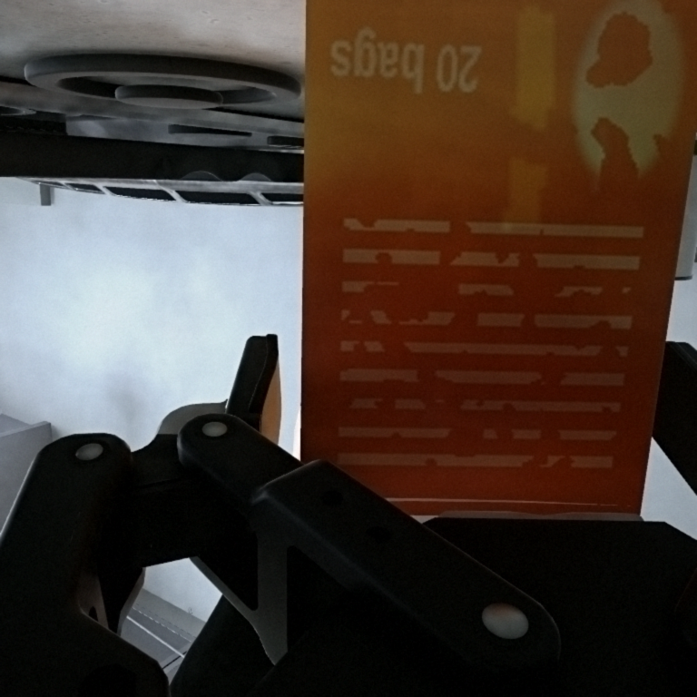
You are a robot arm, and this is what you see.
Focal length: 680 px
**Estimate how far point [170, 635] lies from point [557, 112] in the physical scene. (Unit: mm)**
1133

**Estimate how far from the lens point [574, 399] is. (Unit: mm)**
134

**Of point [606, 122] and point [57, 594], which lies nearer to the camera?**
point [57, 594]

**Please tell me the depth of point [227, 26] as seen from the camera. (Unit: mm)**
191

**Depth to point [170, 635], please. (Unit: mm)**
1084

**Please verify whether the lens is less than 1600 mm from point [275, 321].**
Yep

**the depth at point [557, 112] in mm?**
121

